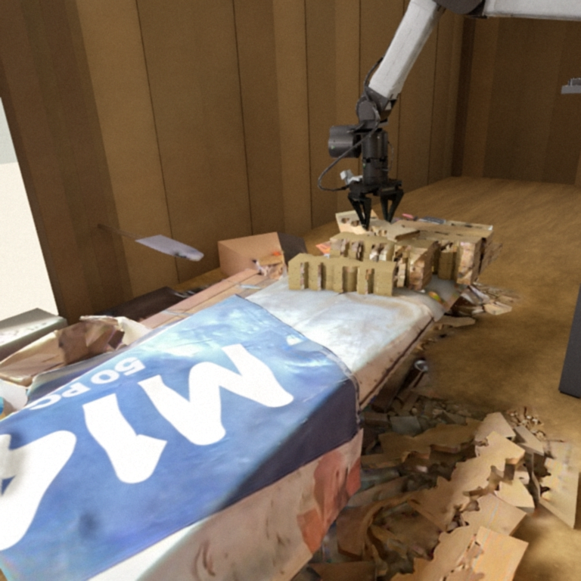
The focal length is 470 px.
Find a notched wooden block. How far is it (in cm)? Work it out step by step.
Pixel: (384, 242)
Opposite edges: (330, 237), (433, 247)
Size in pixels = sqrt((433 - 330)**2 + (247 - 237)**2) = 103 px
True size ~ 23.4 cm
Depth = focal length * true size / size in pixels = 470 * 23.4 / 103 = 106.8 cm
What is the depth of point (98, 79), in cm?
139.3
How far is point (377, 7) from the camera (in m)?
2.26
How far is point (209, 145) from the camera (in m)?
1.74
